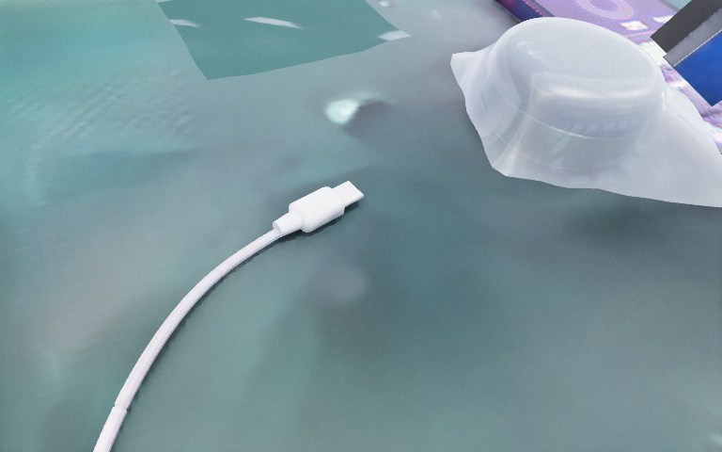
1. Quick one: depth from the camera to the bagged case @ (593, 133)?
Maybe 16.0 cm.
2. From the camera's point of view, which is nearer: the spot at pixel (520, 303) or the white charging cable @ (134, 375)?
That would be the white charging cable @ (134, 375).
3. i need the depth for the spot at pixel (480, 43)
It's 23.1 cm away.
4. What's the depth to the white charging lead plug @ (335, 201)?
It's roughly 14.8 cm from the lens.
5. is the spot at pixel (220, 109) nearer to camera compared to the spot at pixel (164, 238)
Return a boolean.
False
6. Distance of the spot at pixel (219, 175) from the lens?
Close to 15.9 cm.
